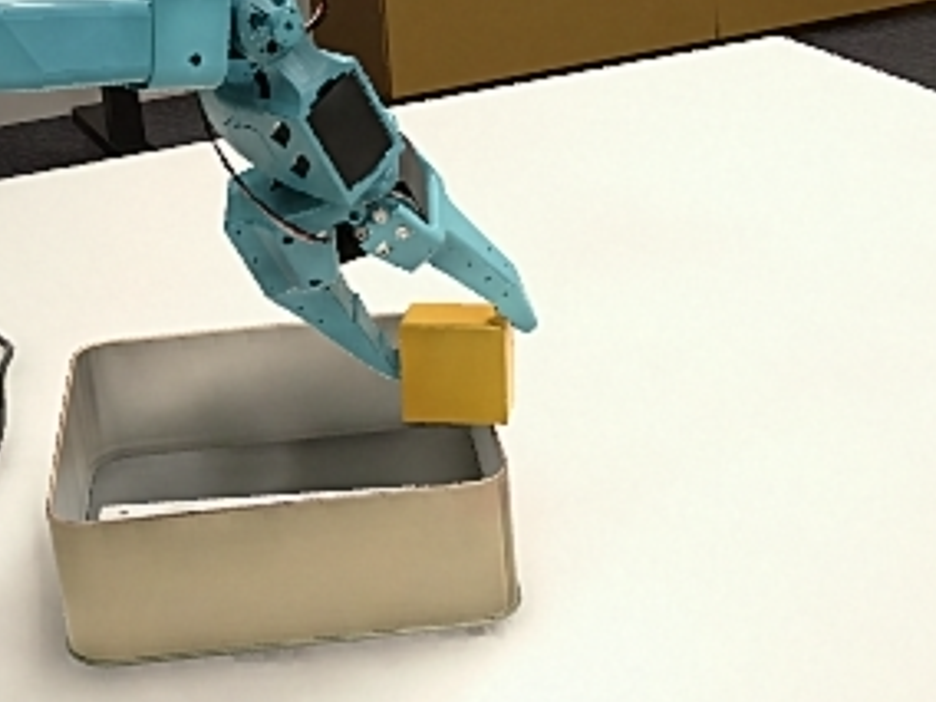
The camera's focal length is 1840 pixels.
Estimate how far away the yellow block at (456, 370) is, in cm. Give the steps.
Actual size ≈ 4.4 cm
Edges: (456, 304), (456, 421)
Size in pixels = 421 - 304 = 117 px
Depth = focal length × actual size / size in pixels = 1840 × 4.4 / 117 = 69.2 cm
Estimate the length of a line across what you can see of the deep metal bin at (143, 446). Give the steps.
Actual size ≈ 18.1 cm
Edges: (46, 510), (506, 461)
Size in pixels = √((506 - 46)² + (510 - 461)²) = 463 px
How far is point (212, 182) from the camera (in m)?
1.186
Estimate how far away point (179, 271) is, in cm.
104.6
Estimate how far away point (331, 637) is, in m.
0.685
